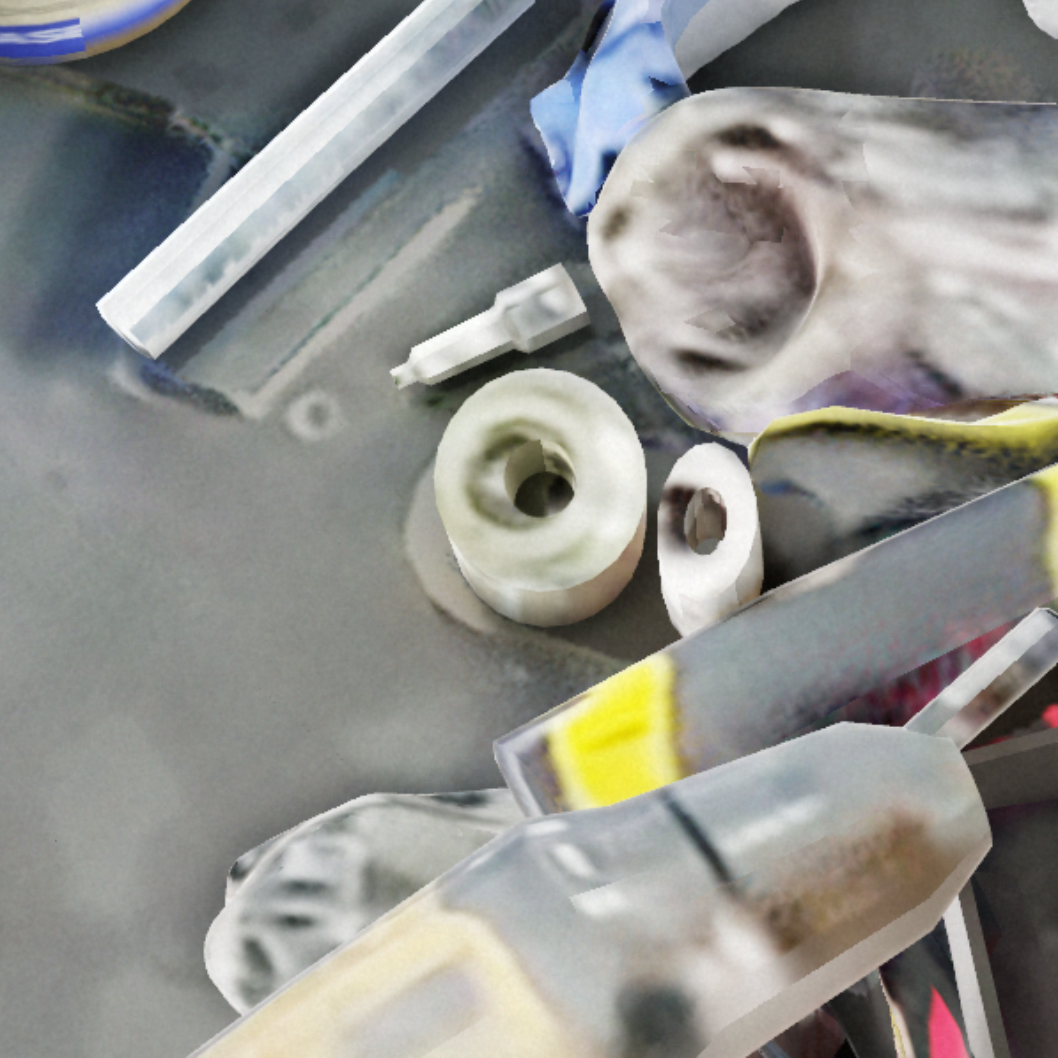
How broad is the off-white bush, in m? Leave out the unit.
0.047

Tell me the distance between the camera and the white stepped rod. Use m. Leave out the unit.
1.077

